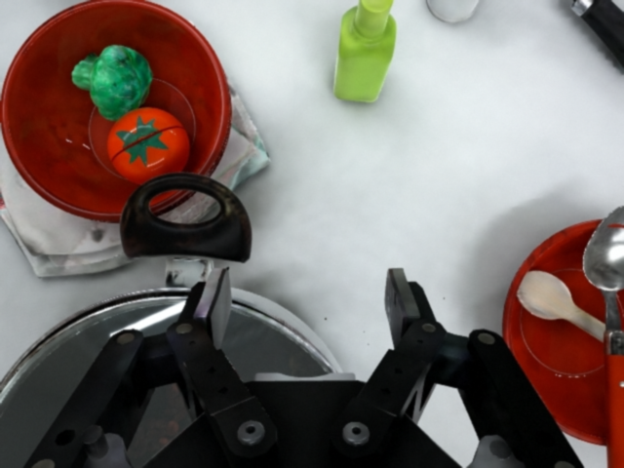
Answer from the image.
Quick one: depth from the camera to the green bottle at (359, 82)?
About 34.5 cm from the camera.
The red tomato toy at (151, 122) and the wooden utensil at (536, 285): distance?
About 32.0 cm, straight-line.
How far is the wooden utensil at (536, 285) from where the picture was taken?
That's 34.8 cm.
